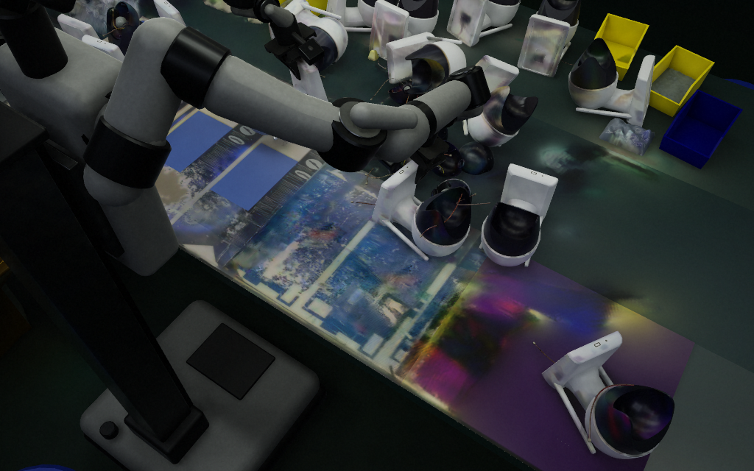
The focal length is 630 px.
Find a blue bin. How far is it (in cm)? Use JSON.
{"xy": [714, 117], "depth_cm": 153.5}
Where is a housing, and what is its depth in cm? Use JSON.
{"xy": [398, 202], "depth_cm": 131.3}
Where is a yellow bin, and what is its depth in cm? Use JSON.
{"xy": [679, 62], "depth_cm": 164.6}
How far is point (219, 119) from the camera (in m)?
1.549
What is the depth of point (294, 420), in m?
1.690
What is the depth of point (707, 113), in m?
1.541
